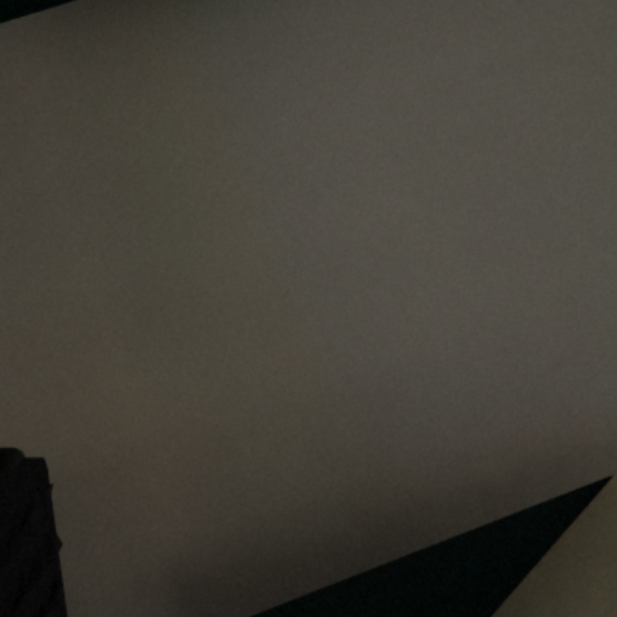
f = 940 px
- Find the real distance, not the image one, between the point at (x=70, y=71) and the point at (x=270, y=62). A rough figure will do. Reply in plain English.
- My estimate is 4 centimeters.
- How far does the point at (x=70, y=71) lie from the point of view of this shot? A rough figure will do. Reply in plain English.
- Roughly 18 centimeters from the viewpoint.
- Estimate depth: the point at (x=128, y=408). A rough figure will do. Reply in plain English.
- 17 centimeters or so.
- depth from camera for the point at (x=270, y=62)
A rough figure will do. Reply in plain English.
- Approximately 18 centimeters.
